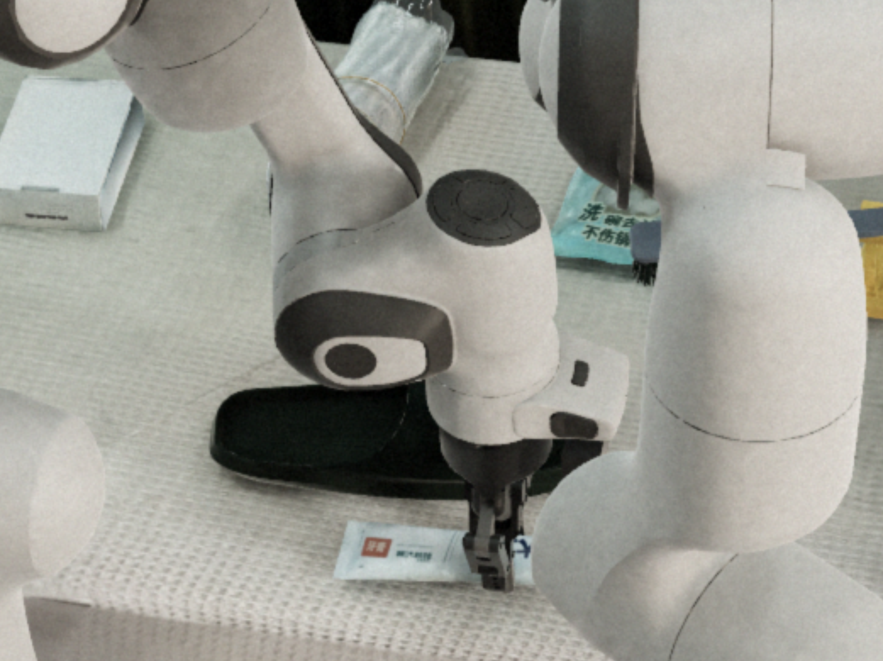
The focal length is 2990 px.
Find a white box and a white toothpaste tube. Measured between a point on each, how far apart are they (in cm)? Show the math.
White box: pixel (53, 124), depth ≈ 237.7 cm
White toothpaste tube: pixel (368, 549), depth ≈ 210.4 cm
Difference in the image plane ≈ 42.5 cm
Depth difference = 237.7 − 210.4 = 27.3 cm
Total distance = √(difference in the image plane² + depth difference²) = √(42.5² + 27.3²) = 50.5 cm
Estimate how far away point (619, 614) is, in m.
1.605
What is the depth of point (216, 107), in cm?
169.4
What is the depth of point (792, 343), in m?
1.419
